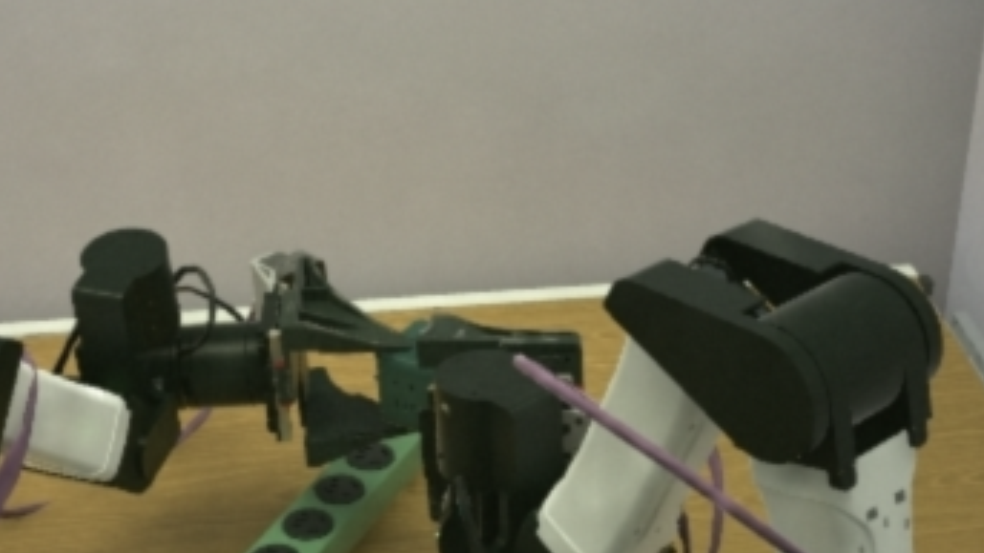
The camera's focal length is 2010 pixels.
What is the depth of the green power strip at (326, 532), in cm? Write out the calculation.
Actual size: about 5.2 cm
Endpoints: (292, 503), (349, 552)
Size in pixels = sqrt((349 - 292)^2 + (552 - 503)^2) = 75 px
Distance = focal length * actual size / size in pixels = 2010 * 5.2 / 75 = 139.4 cm
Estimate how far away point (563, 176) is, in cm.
166.9
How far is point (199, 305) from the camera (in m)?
1.686
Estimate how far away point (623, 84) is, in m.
1.633
